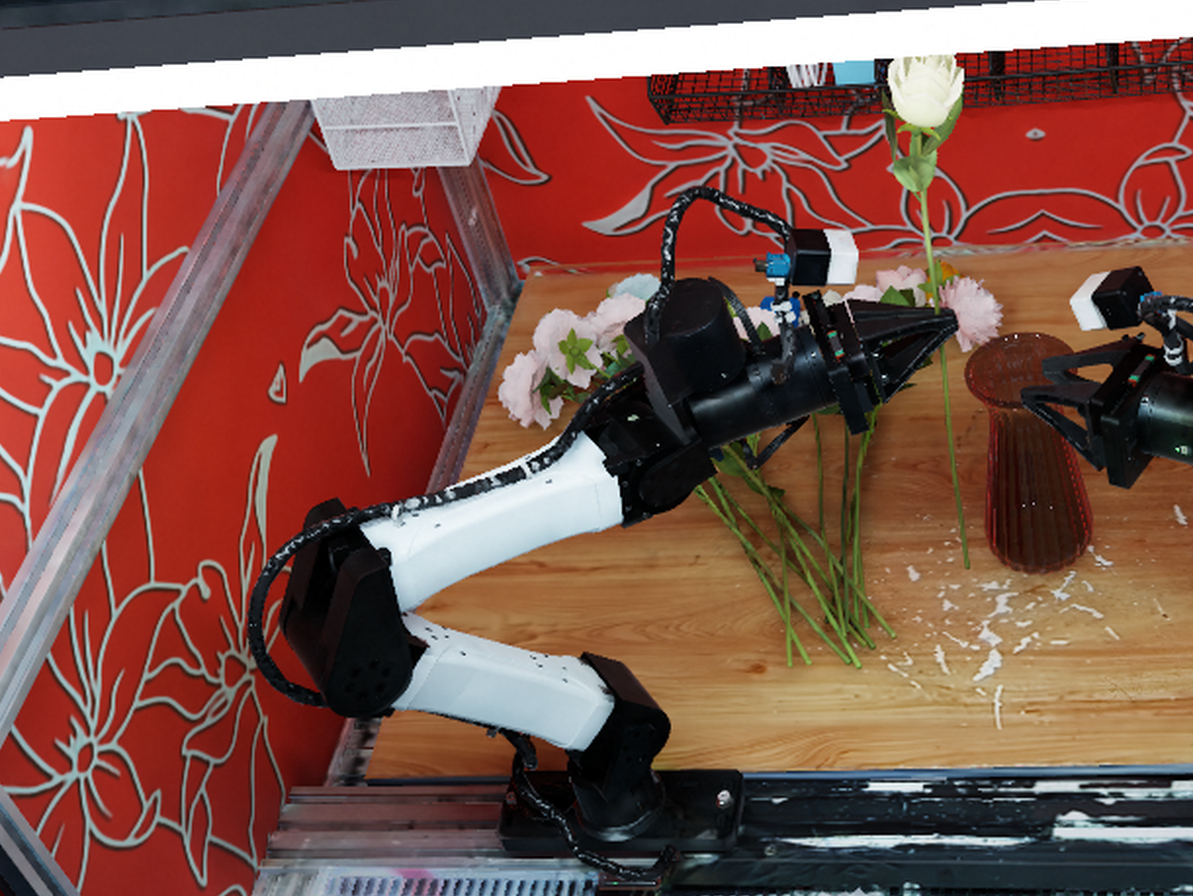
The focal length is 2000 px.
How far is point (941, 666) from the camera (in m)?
1.76
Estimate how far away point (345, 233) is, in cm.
190.9
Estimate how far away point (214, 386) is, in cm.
164.4
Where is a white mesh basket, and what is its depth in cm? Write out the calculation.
Location: (466, 104)
Edge pixels: (322, 136), (486, 124)
Size in the image = sqrt((486 - 322)**2 + (136 - 124)**2) = 164 px
Actual size ~ 14.7 cm
Depth = focal length * actual size / size in the image = 2000 * 14.7 / 164 = 179.3 cm
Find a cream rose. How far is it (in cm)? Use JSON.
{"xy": [920, 104], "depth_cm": 131.3}
